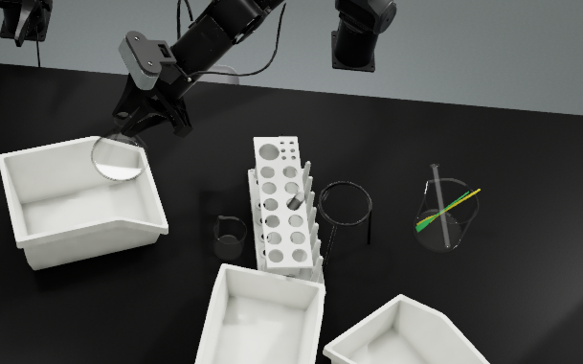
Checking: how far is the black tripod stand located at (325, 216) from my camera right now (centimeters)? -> 140 centimeters
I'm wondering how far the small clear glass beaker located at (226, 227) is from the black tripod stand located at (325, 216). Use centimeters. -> 17 centimeters
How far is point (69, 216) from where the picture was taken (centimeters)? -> 149 centimeters
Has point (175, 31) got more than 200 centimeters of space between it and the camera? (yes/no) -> yes
